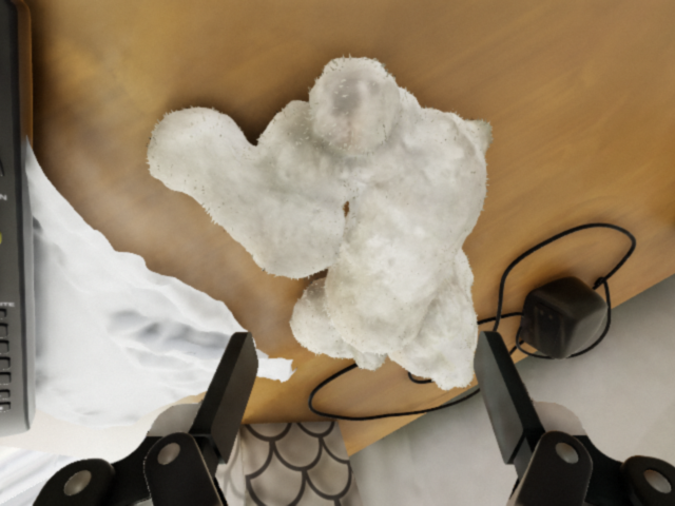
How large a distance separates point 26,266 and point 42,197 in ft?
0.10

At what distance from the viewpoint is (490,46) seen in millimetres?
141

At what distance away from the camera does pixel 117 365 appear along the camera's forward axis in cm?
19.9

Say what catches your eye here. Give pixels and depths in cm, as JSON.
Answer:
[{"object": "black power cord", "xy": [560, 235], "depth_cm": 24.0}, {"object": "white plush toy", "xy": [365, 311], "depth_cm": 13.8}]

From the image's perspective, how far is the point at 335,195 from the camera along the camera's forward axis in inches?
4.68

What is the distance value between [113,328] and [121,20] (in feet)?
0.44

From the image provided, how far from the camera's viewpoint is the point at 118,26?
108 mm

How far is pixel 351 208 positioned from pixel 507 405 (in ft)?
0.29

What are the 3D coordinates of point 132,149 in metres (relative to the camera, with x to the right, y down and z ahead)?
(-0.077, -0.040, 0.131)

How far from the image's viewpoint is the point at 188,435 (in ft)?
0.29

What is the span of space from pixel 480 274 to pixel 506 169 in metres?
0.09

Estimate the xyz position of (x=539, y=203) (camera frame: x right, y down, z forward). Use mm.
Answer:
(145, -35, 220)

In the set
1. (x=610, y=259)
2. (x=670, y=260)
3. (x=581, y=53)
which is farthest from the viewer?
(x=670, y=260)

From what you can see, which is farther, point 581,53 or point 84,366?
point 84,366

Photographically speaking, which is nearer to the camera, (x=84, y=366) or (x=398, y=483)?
(x=84, y=366)

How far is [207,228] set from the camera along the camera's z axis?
0.527 feet

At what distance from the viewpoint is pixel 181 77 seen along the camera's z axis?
0.12 metres

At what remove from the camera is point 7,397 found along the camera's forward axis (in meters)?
0.16
